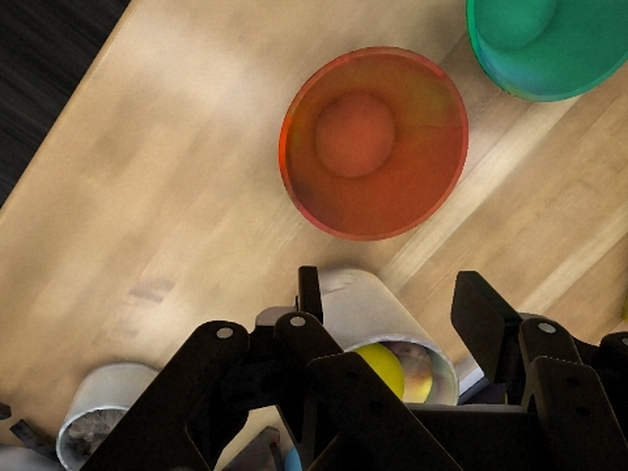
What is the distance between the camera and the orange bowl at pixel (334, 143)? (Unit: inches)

13 in from the camera.

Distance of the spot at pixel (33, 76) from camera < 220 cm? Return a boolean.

True

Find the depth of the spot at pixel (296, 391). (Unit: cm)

12 cm.

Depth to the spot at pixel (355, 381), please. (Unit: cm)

9 cm from the camera.

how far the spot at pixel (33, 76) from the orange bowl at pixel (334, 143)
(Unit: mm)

Close to 1187 mm.

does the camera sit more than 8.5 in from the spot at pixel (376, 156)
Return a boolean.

True

